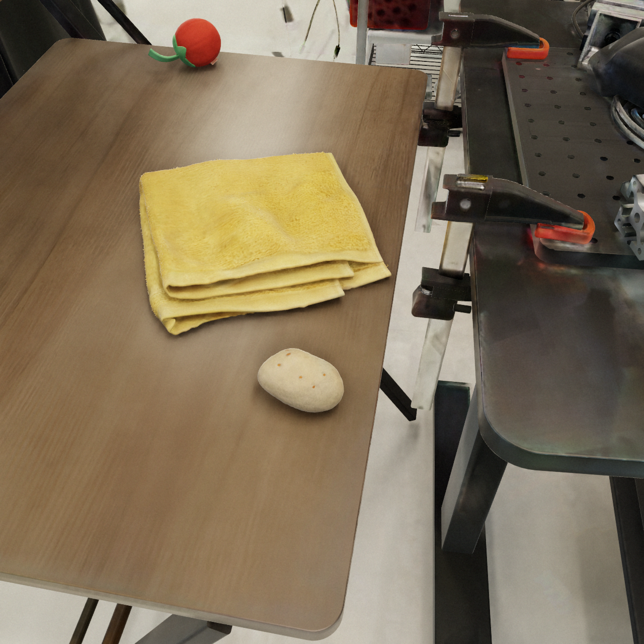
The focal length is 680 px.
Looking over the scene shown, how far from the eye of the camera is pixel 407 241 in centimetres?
166.5

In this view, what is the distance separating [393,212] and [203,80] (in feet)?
0.997

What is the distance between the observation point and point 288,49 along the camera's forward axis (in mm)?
2365

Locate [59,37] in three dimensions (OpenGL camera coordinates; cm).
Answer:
(-54.8, 59.3, -142.4)

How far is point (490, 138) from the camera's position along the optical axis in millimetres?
568

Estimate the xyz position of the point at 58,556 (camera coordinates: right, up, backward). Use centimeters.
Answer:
(-15.1, -13.4, -39.0)

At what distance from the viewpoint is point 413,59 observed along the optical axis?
2.316 metres

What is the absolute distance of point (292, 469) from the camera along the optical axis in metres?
0.429

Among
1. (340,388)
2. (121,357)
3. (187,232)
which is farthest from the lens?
(187,232)

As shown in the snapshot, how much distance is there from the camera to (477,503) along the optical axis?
0.930 m

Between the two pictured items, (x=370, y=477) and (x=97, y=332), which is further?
(x=370, y=477)

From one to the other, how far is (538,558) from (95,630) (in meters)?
0.710

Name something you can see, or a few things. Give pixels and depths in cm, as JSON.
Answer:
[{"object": "beige potato", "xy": [315, 384], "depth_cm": 43.6}, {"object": "red tomato", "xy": [204, 38], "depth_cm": 74.9}, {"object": "yellow folded towel", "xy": [208, 267], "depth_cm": 52.5}]

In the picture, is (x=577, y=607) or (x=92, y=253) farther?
(x=577, y=607)

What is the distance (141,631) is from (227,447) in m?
0.746

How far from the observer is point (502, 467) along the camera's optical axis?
0.860 metres

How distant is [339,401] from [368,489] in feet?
2.611

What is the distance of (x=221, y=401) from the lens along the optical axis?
0.464 metres
